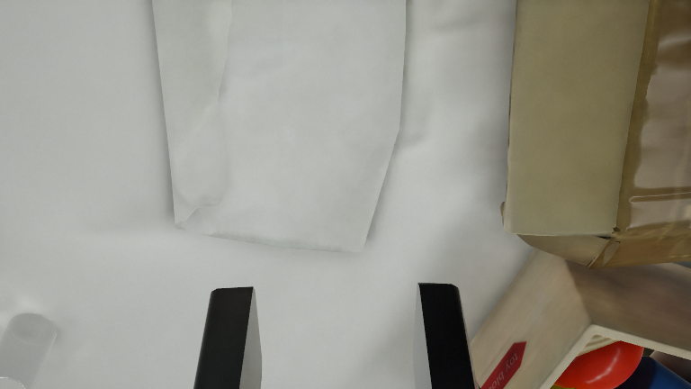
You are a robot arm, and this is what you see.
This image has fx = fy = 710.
[request] Would you say the spot at pixel (614, 306) is behind the spot at pixel (475, 366), depth-wise, from the camera's view?
[A] Yes
[B] No
[reply] [B]
[request] Could you work out the distance between the spot at pixel (365, 3) and the spot at pixel (614, 306)?
[A] 33.1cm
[B] 7.5cm
[C] 15.7cm
[D] 3.6cm
[reply] [C]
[request] Distance of the spot at pixel (231, 73) from the lens?
[A] 27.3cm
[B] 15.2cm
[reply] [A]
[request] When you look at this photo, can you tell me which of the two, the spot at pixel (365, 3) or the spot at pixel (524, 309), is positioned farther away from the camera that took it?
[A] the spot at pixel (524, 309)
[B] the spot at pixel (365, 3)
[reply] [A]
[request] Estimate the distance that separates the spot at pixel (475, 366) and the spot at pixel (231, 73).
[A] 66.0cm
[B] 19.1cm
[C] 35.5cm
[reply] [B]
[request] Based on this photo, what's the distance between the spot at pixel (435, 126) and the spot at pixel (524, 309)?
[A] 9.8cm
[B] 4.5cm
[reply] [A]
[request] depth from camera for the spot at pixel (435, 126)
[A] 15.1cm
[B] 3.9cm
[C] 7.7cm
[D] 29.4cm
[reply] [D]
